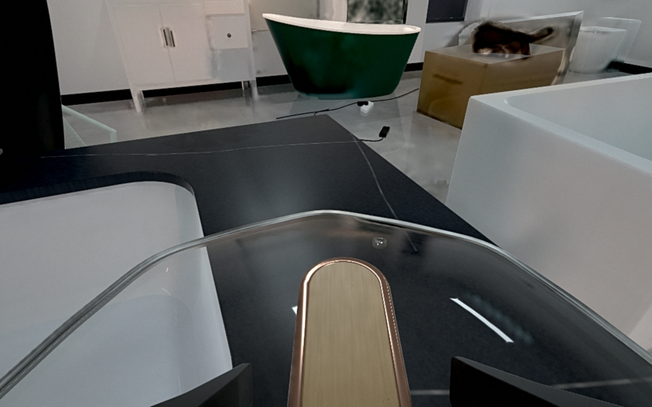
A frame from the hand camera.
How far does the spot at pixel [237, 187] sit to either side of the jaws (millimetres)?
91 millimetres to the left.
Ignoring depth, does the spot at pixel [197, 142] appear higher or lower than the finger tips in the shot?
Higher.
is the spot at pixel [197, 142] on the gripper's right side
Nope.
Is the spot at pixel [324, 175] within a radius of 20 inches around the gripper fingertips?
Yep.
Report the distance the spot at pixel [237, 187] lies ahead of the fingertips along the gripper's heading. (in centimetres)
23.2 centimetres.
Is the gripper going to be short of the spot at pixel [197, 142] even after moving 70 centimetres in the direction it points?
Nope.
